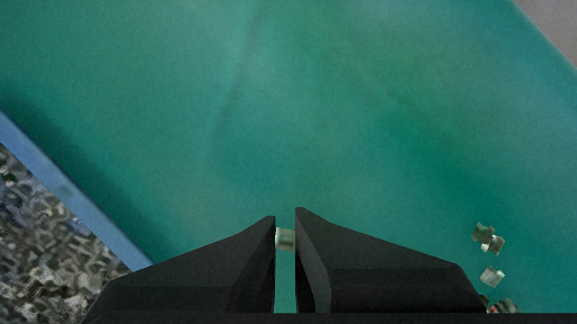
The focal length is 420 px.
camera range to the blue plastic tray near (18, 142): 14 cm
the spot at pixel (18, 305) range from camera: 17 cm
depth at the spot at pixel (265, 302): 11 cm
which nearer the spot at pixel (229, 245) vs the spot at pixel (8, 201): the spot at pixel (229, 245)
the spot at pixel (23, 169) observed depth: 15 cm
